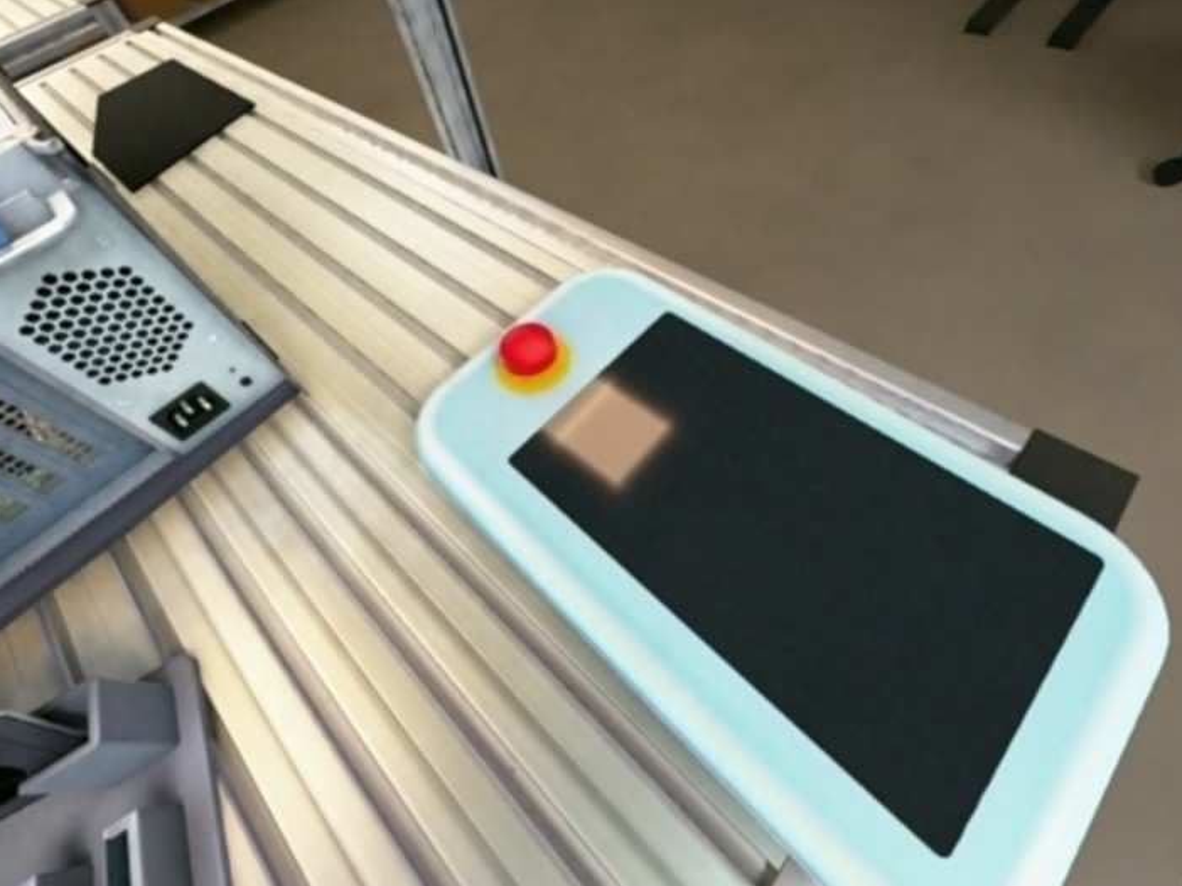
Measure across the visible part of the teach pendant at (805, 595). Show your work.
True span ≈ 14.7 cm
Edge pixels: (668, 727), (961, 447)
Apparent span = √((961 − 668)² + (727 − 447)²) = 405 px
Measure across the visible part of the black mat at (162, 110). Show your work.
True span ≈ 15.9 cm
Edge pixels: (96, 159), (209, 77)
Apparent span = √((209 − 96)² + (159 − 77)²) = 140 px
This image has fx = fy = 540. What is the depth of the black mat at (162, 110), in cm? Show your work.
Depth = focal length × true span / apparent span = 540 × 15.9 / 140 = 61.3 cm
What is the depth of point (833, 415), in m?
0.217
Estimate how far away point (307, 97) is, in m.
0.565
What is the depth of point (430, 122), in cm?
182.7
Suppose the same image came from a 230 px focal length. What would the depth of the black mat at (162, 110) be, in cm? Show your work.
Depth = focal length × true span / apparent span = 230 × 15.9 / 140 = 26.1 cm
